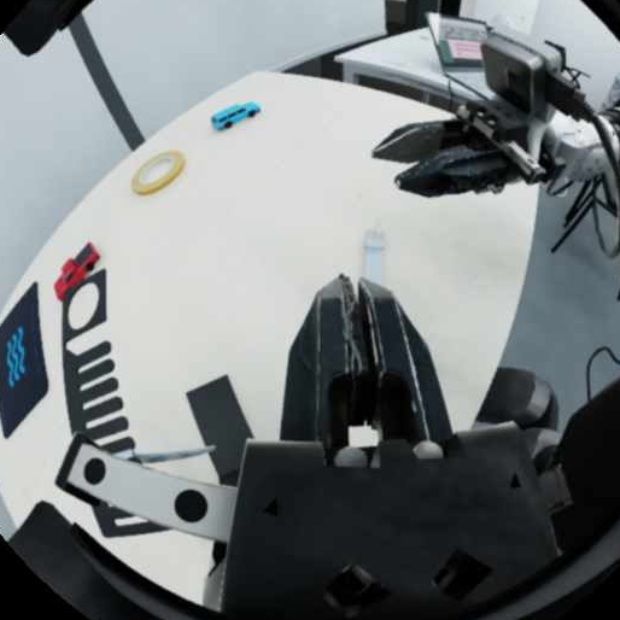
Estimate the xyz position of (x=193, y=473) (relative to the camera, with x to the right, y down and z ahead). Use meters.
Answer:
(-0.123, 0.174, 0.247)

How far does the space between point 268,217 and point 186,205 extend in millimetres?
147

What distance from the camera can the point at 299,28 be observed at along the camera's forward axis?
69.9 cm

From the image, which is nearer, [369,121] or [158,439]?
[158,439]

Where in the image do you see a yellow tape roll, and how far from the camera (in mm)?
(145, 168), 438 mm

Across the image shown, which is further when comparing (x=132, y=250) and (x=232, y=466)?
(x=132, y=250)

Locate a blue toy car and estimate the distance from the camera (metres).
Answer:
(244, 111), 0.459 metres

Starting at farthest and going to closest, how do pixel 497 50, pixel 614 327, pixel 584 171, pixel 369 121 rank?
pixel 614 327, pixel 369 121, pixel 584 171, pixel 497 50

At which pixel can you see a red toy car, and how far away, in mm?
(86,263), 349 mm

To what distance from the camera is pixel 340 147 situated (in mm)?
409

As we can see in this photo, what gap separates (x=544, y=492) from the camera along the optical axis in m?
0.043

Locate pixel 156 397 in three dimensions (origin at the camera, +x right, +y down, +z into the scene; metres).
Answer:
(-0.177, 0.103, 0.282)

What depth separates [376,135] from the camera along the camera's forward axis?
41.7 centimetres

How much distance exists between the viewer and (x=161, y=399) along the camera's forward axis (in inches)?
11.03

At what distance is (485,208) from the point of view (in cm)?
33.6

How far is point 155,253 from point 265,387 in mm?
253

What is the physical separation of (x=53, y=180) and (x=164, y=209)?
0.418 meters

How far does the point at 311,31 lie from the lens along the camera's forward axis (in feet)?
2.450

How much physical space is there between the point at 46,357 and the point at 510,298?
2.243ft

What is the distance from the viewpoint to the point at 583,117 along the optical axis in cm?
6.9
